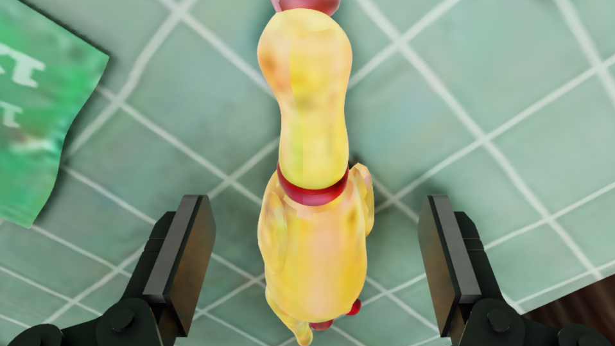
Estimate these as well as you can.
Query: Relative to the hand, does the spot at (538, 203) fall on the left or right?
Result: right
Query: How far back from the lens is the spot at (538, 203)? Round it. Say it as you would aloud.
Result: six inches
